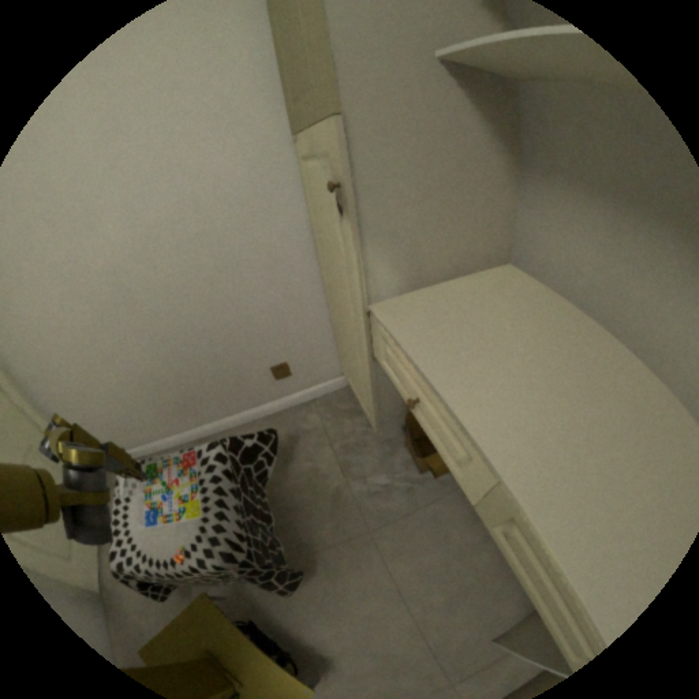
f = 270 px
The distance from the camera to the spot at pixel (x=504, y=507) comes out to 0.348m.
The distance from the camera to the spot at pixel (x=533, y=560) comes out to 0.279m.
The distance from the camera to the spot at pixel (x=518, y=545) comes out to 0.318m.
